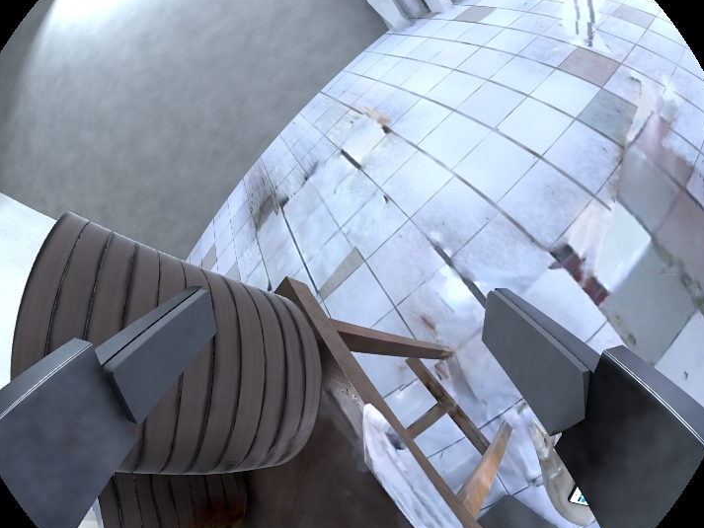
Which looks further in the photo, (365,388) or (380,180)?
(380,180)

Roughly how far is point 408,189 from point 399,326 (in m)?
0.685

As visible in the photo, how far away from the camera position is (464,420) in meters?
0.654

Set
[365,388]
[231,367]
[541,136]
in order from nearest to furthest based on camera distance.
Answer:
[231,367] → [365,388] → [541,136]

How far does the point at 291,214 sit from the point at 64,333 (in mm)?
1900

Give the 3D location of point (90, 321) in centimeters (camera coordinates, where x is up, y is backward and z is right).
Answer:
(-3.5, -11.6, -16.1)

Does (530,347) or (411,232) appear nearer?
(530,347)

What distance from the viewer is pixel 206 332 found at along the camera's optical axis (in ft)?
0.233

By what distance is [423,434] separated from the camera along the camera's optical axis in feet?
3.029

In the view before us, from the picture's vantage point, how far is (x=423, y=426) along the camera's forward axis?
27.73 inches

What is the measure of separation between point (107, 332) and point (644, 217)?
1.379 metres

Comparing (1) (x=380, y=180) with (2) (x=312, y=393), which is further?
(1) (x=380, y=180)

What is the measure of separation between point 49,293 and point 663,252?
4.563 ft

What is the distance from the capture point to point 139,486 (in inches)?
7.35

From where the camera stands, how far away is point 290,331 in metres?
0.269

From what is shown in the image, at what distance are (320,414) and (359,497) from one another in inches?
4.53

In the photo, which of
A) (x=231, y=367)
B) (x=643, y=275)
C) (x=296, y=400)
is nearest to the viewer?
(x=231, y=367)

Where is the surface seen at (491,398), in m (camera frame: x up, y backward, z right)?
(-0.476, -0.832, 0.497)

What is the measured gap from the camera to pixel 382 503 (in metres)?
0.217

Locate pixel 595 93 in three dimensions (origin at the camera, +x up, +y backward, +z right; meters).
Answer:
(0.860, -0.837, 1.237)

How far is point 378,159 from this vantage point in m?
1.592

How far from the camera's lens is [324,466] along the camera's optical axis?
274 mm

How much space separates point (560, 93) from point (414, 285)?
4.218 feet
